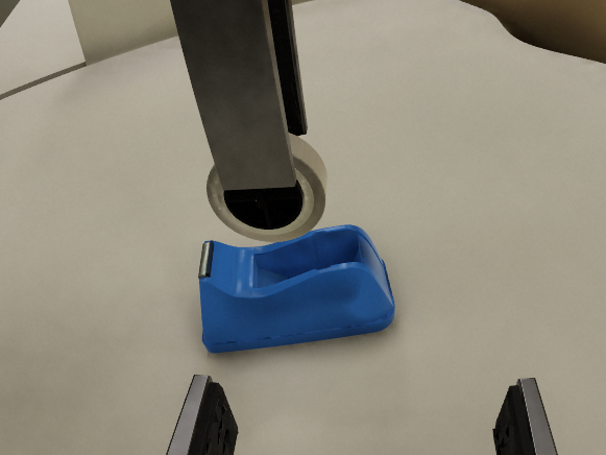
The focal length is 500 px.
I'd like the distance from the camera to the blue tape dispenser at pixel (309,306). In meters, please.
It's roughly 0.249 m from the lens.
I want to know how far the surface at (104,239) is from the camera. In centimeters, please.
35.6 cm from the camera.
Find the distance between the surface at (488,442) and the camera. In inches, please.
The camera is 7.9 in from the surface at (488,442).
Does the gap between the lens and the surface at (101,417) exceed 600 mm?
No
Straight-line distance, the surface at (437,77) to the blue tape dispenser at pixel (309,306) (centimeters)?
That's roughly 32.7 cm.
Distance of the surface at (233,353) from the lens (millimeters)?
Looks like 265 mm.
